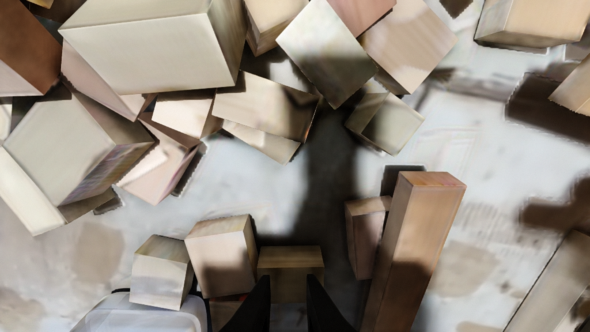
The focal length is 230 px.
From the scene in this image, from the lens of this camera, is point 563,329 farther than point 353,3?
Yes

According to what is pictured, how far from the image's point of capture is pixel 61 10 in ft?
0.242

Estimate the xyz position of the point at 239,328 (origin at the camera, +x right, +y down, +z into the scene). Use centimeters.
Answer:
(-1.4, 4.2, 6.1)

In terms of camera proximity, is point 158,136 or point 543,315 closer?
point 158,136

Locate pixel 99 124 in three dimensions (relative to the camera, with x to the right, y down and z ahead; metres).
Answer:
(-0.057, -0.012, 0.068)

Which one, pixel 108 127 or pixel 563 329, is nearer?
pixel 108 127

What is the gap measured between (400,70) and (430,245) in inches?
2.53

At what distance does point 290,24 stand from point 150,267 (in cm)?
11.0

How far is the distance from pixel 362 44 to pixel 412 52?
18 millimetres

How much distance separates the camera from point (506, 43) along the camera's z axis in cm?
9.3

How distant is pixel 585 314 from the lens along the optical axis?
114 millimetres

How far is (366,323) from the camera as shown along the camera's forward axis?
114 mm

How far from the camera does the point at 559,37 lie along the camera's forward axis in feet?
0.266

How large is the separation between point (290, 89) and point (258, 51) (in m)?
0.030

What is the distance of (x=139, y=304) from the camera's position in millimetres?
113

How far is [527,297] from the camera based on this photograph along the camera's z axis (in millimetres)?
131

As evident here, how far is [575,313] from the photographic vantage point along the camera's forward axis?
11.4 cm
